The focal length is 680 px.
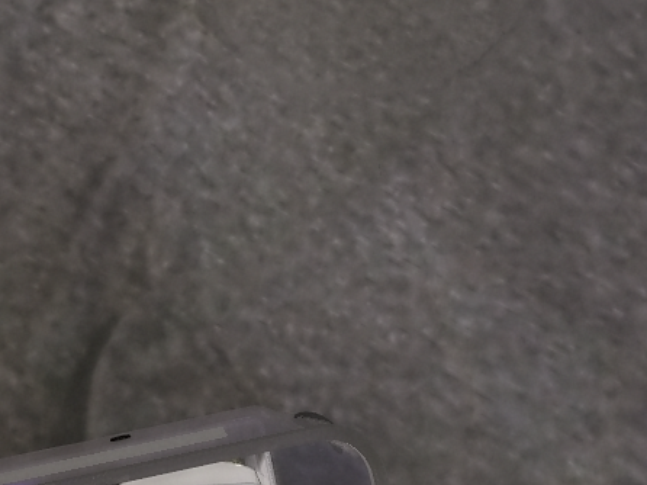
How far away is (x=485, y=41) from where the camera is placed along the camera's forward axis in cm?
22.1

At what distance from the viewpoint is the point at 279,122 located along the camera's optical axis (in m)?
0.206

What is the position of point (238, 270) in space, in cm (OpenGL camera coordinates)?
(-2.6, -0.8, -20.1)

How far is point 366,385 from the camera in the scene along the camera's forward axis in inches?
8.22

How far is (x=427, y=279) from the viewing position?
217 mm

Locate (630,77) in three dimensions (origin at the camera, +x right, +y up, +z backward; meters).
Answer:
(0.094, 0.053, -0.233)

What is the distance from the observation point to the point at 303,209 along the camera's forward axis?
0.207 metres

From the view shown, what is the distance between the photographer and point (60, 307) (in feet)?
0.610

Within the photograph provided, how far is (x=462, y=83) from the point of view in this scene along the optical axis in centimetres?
22.0

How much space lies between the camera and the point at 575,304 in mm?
226

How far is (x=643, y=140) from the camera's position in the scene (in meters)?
0.232

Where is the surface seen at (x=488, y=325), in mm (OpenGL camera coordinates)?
(47, -24, -222)
